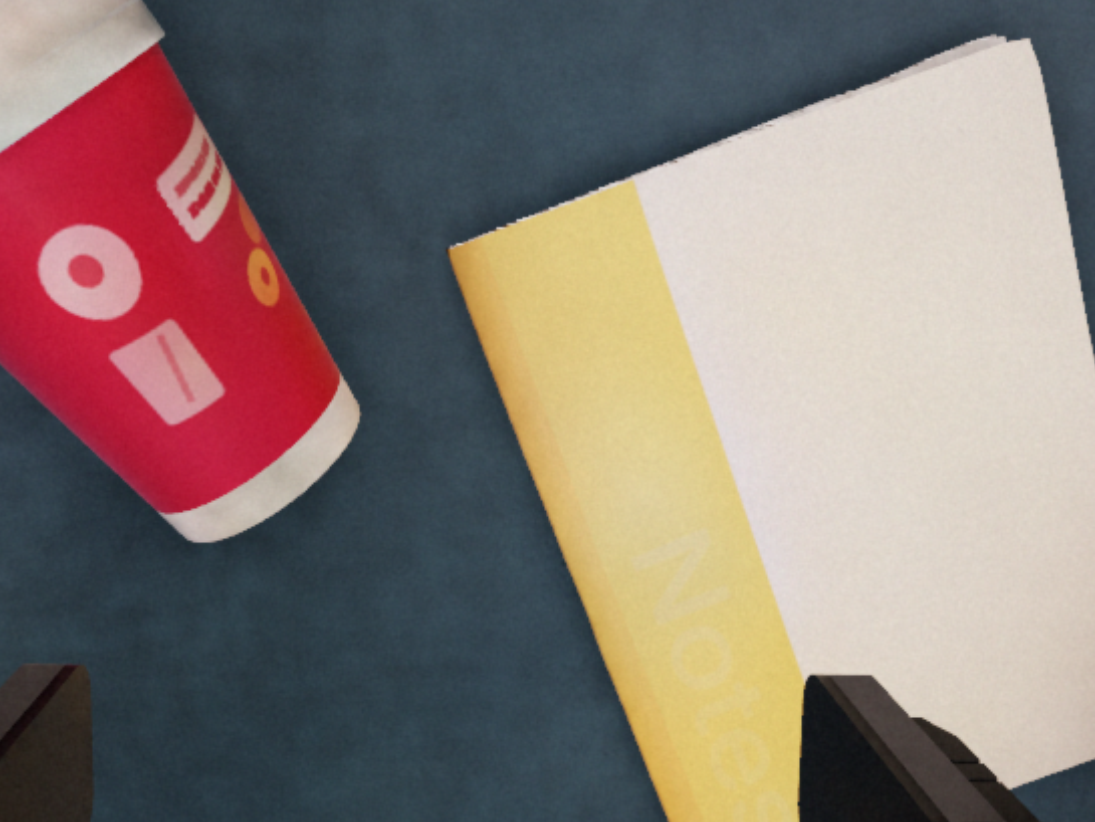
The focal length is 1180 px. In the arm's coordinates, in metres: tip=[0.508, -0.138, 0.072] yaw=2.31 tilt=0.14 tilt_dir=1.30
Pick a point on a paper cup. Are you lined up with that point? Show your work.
Paper cup: pixel (163, 292)
Going straight down, the gripper lands at: (403, 385)
Gap right in the picture ≈ -0.051 m
Gap up in the picture ≈ 0.037 m
Picture right, in the arm's axes = (cos(yaw), sin(yaw)) = (cos(2.31), sin(2.31)) = (-0.674, 0.739)
Picture up, in the arm's axes = (-sin(yaw), cos(yaw)) = (-0.739, -0.674)
Move = gap right · picture right + gap up · picture up = -0.051 · (-0.674, 0.739) + 0.037 · (-0.739, -0.674) = (0.007, -0.063) m
Target = tip + move = (0.508, -0.138) + (0.007, -0.063) = (0.515, -0.201) m
Distance to move = √(0.007² + (-0.063)²) = 0.063 m
Lined up (within 0.02 m)? 0.063 ≥ 0.02, so no
